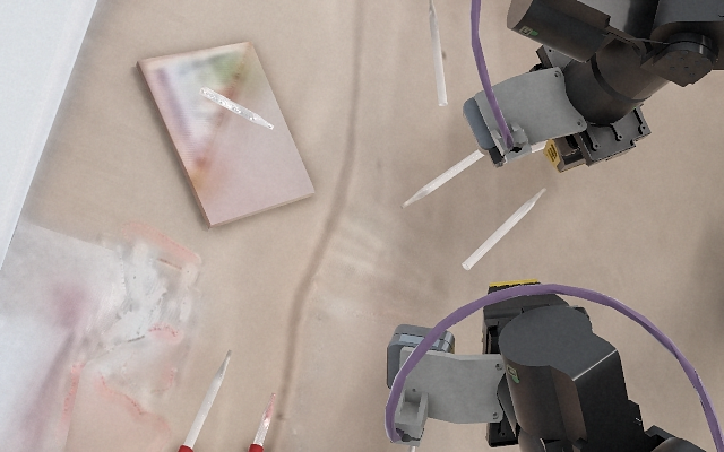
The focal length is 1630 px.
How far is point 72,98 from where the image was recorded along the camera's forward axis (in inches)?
48.08

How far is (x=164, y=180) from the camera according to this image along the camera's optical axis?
1222 millimetres

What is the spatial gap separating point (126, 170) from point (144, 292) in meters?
0.10

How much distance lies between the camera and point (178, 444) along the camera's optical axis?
1.16m

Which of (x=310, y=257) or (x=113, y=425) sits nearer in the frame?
(x=113, y=425)

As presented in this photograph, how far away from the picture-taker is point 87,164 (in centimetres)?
120.8

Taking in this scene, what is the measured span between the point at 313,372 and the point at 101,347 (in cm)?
15.8

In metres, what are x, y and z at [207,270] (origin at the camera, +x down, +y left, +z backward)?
(0.033, 0.114, -1.208)

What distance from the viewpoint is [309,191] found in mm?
1242

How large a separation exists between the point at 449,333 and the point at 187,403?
21.0 cm

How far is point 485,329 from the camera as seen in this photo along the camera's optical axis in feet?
3.53

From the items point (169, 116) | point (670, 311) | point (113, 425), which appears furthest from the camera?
point (670, 311)

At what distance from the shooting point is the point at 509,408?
1.06 metres

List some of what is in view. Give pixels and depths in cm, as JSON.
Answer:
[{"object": "tube", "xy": [437, 38], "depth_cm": 132.0}, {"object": "pink rectangular block", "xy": [242, 149], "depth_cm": 123.7}]

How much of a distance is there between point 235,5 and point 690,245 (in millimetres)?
418

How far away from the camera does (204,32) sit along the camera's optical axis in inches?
50.02

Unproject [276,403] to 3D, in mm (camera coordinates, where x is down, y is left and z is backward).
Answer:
(130, 62, -1191)

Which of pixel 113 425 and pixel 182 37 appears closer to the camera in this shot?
pixel 113 425
